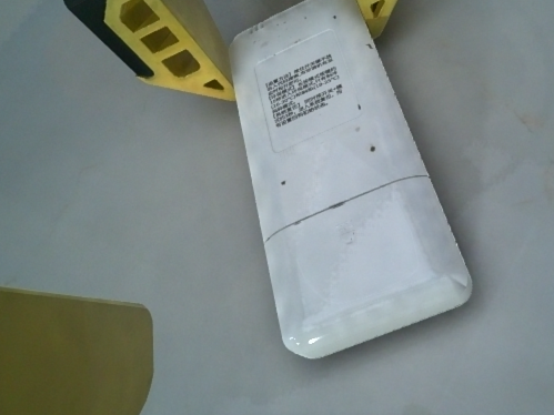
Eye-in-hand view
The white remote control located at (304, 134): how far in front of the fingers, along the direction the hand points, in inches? 3.2 in along the approach axis.
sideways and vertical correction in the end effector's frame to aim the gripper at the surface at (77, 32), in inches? Move 6.6 in to the left and 3.7 in up.
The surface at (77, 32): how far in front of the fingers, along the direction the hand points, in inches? 8.5 in along the approach axis.
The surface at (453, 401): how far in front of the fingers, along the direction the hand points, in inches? 1.8 in along the approach axis.
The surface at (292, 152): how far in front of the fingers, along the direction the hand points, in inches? 3.1 in along the approach axis.
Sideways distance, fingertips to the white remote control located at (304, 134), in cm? Something like 2.7 cm to the left.
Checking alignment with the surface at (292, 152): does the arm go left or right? Easy: left.
